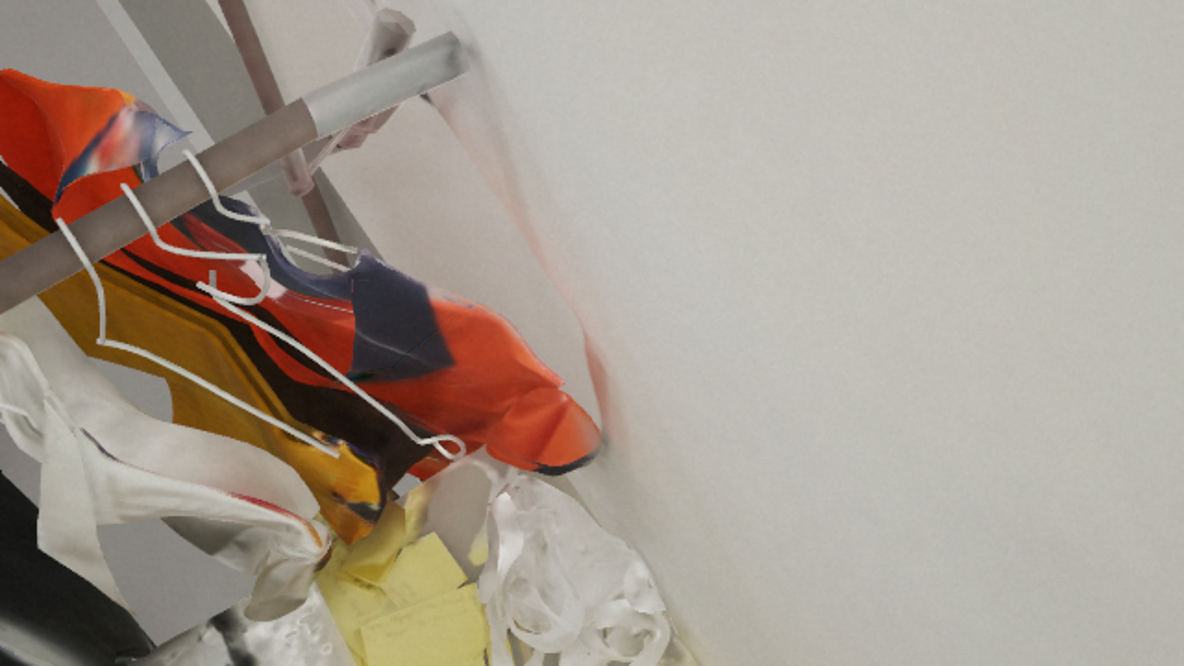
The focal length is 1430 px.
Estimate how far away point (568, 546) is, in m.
1.269
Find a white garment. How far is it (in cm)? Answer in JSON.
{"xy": [171, 468], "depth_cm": 98.2}
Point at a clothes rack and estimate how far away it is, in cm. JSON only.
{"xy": [320, 135], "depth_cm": 88.2}
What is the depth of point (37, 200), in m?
1.067
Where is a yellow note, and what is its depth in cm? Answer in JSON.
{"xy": [428, 576], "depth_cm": 129.4}
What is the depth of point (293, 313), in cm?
107.3
